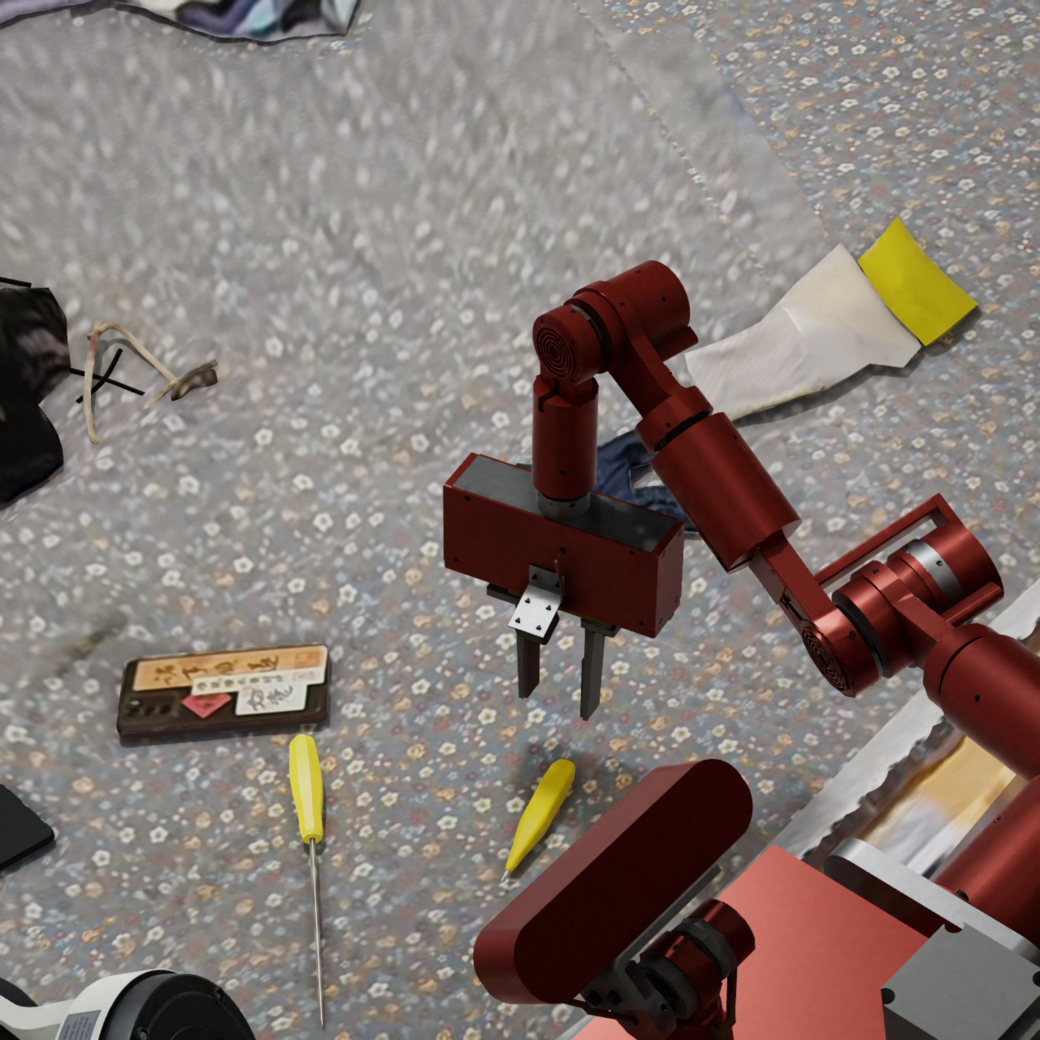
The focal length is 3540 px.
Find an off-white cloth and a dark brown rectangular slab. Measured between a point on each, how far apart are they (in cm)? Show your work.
Off-white cloth: at (846, 338), depth ~ 276.8 cm
Dark brown rectangular slab: at (192, 701), depth ~ 260.8 cm
Difference in the image plane ~ 56.8 cm
Depth difference = 276.8 - 260.8 = 16.0 cm
Total distance = sqrt(difference in the image plane**2 + depth difference**2) = sqrt(56.8**2 + 16.0**2) = 59.0 cm
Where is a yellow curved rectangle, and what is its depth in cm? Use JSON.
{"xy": [894, 278], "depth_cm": 279.9}
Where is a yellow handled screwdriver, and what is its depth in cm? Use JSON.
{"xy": [312, 825], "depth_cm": 250.2}
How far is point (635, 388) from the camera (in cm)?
232.8
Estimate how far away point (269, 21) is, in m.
3.135
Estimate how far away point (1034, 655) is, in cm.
216.8
